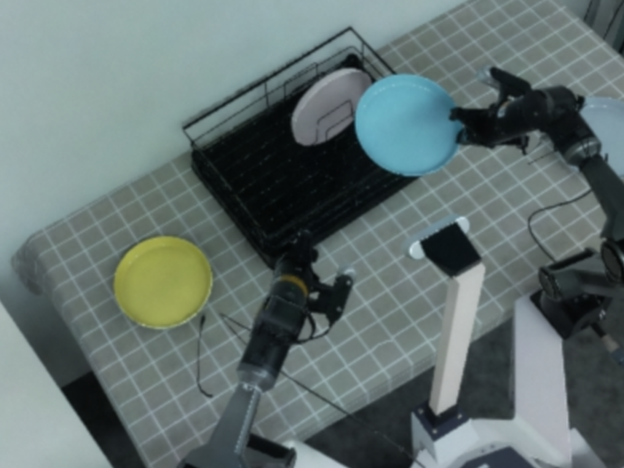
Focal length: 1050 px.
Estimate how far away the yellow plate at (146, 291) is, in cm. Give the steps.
Physical size ≈ 18.2 cm
Edge pixels: (129, 316), (197, 247)
Size in the image = √((197 − 129)² + (316 − 247)²) = 97 px
Depth = focal length × physical size / size in the image = 1050 × 18.2 / 97 = 197.0 cm
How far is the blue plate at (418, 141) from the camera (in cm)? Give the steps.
Physical size ≈ 17.9 cm
Edge pixels: (409, 75), (409, 175)
Size in the image = 175 − 75 = 100 px
Depth = focal length × physical size / size in the image = 1050 × 17.9 / 100 = 187.9 cm
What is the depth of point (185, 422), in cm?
183.7
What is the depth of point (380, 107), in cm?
182.3
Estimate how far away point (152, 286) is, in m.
1.976
